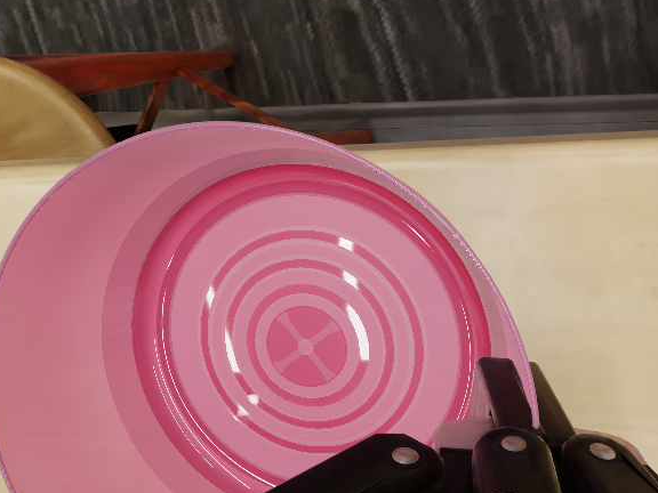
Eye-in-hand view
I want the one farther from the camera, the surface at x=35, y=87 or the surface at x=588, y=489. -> The surface at x=35, y=87
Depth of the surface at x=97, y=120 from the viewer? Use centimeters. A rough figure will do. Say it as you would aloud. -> Sixty-three centimetres
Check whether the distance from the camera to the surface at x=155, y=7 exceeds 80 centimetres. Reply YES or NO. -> YES
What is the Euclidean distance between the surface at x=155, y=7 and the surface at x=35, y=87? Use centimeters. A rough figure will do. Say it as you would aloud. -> Seventy-two centimetres
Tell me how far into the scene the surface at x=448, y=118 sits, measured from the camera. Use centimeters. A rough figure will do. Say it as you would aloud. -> One hundred sixteen centimetres
